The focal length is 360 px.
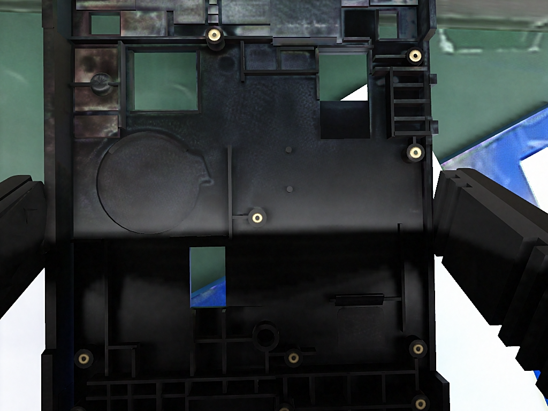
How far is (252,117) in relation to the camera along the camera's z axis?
0.238 ft

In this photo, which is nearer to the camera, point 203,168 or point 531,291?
point 531,291

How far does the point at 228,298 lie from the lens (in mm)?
72

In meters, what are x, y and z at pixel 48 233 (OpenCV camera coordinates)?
(-0.042, 0.005, 0.066)

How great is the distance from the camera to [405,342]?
7.1cm

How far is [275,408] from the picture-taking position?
0.067 metres

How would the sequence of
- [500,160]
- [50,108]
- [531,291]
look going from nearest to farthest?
[531,291], [50,108], [500,160]

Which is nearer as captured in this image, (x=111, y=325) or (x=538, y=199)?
(x=111, y=325)

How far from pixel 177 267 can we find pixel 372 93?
0.053m

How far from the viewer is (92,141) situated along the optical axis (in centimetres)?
7.2

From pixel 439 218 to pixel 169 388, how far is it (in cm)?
6.3

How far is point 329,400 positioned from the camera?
0.227 ft

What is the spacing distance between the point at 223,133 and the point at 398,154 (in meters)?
0.036

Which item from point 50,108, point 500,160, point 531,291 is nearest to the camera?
point 531,291

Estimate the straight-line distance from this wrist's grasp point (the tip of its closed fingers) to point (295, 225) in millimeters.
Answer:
10

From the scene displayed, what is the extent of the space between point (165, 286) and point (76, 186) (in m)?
0.027

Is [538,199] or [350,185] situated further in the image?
[538,199]

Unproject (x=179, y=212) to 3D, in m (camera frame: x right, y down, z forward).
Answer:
(-0.019, 0.001, 0.072)

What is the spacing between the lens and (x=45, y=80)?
0.067 metres

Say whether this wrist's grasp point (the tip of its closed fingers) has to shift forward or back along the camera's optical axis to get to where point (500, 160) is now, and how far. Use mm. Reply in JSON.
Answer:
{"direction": "forward", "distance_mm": 65}

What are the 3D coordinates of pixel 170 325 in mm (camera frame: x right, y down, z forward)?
(-21, 24, 71)

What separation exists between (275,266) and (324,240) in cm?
1.1

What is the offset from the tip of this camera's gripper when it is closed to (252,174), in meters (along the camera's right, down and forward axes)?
(0.000, -0.007, 0.001)

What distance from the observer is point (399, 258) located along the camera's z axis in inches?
2.84

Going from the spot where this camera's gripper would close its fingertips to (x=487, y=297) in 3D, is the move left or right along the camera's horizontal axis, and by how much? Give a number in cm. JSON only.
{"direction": "right", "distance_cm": 3.8}

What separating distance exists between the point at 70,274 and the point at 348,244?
0.184 ft

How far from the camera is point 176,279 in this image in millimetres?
71
